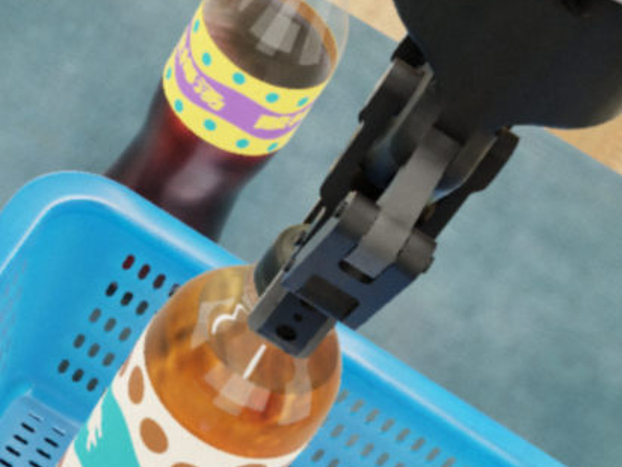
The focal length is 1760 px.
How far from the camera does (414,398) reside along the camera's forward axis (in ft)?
2.41

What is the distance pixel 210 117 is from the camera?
74.1cm

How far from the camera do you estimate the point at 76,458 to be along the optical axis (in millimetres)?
606

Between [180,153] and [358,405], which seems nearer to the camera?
[180,153]

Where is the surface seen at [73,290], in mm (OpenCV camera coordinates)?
(-101, 24, 745)

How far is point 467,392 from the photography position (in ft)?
2.95

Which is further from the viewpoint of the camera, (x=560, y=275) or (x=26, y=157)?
(x=560, y=275)

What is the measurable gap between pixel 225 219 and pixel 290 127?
7.3cm

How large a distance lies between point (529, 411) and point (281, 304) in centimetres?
42.3

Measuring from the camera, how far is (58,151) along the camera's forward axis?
0.87 meters

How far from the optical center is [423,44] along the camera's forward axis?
436 mm

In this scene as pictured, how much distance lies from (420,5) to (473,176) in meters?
0.06

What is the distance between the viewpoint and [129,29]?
0.95m

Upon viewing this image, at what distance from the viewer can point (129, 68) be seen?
934mm

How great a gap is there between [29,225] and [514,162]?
1.343ft

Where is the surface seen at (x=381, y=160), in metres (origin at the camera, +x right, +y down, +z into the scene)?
(0.018, -0.019, 0.462)

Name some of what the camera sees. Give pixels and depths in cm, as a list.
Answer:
- cola bottle (275, 70): 71.9 cm
